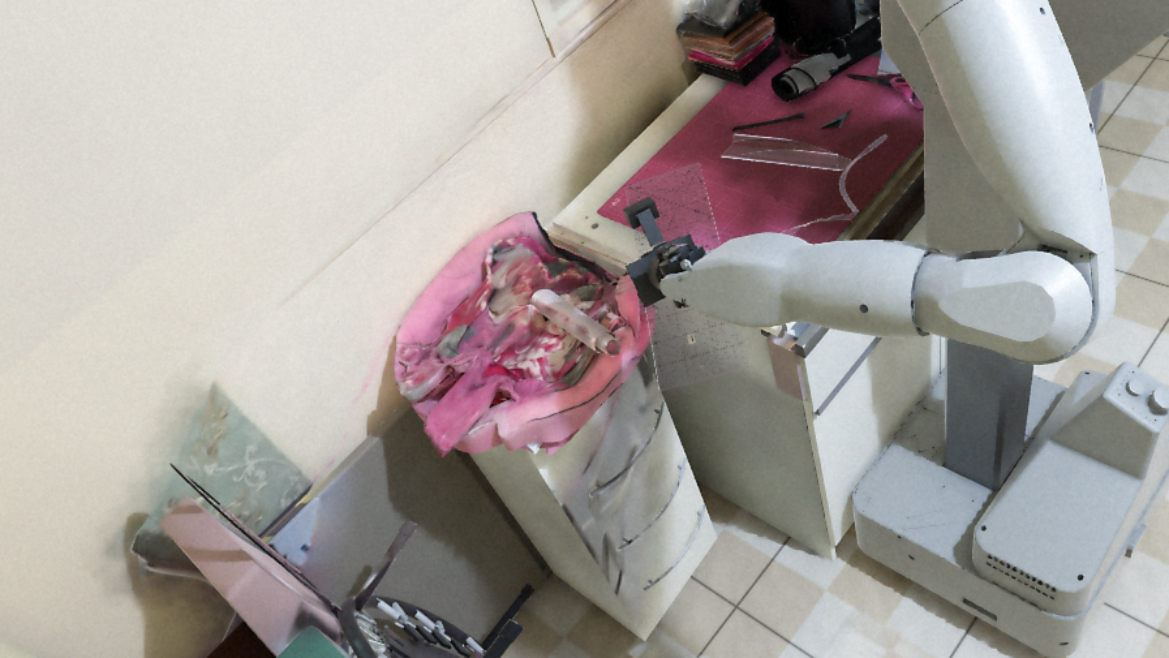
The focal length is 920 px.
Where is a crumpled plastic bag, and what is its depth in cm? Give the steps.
Pixel: (716, 0)
Edges: (685, 9), (759, 0)
Span in the image = sqrt((759 - 685)^2 + (9 - 0)^2) = 75 px
Physical span ≈ 15.2 cm
Depth = focal length * physical span / span in the image = 920 * 15.2 / 75 = 186.5 cm
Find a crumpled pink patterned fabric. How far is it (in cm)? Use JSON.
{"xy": [484, 347], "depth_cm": 162.5}
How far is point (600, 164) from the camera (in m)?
1.90
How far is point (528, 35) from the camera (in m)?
1.63
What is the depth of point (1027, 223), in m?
0.85
